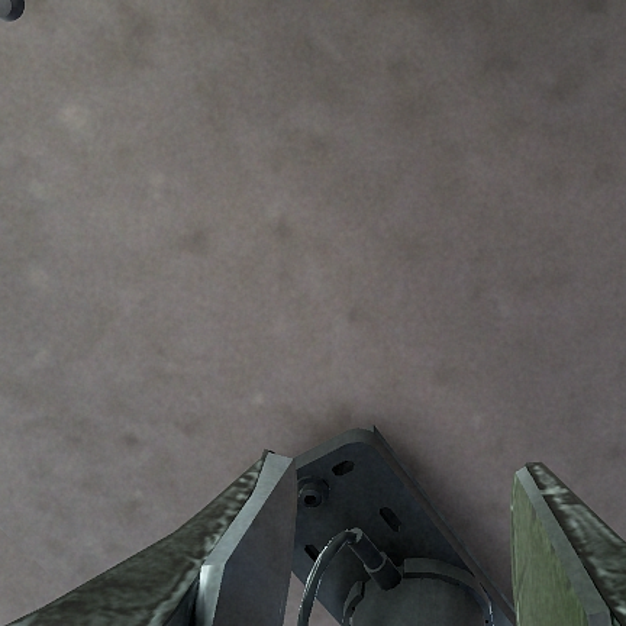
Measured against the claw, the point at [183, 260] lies left.
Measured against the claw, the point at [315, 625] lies left.
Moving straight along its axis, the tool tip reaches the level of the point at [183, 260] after 183 millimeters.
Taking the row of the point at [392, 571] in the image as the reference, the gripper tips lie above it.
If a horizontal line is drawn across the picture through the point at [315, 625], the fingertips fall above it.
